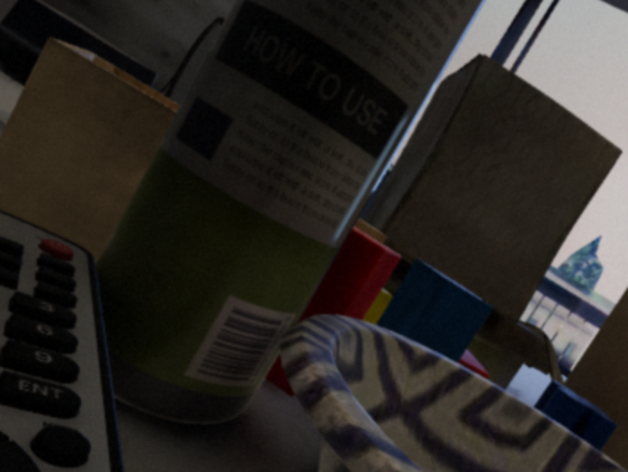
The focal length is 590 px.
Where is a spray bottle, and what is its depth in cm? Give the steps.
Location: (224, 266)
Opposite edges: (205, 60), (393, 158)
Apparent size = √((393 − 205)² + (158 − 60)²) = 212 px
True size ≈ 4.7 cm
Distance = focal length × true size ÷ apparent size = 590 × 4.7 ÷ 212 = 13.1 cm
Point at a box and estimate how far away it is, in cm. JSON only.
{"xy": [473, 167], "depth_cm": 36.1}
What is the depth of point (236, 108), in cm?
12.5
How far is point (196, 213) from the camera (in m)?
0.127
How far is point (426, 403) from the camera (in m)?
0.193
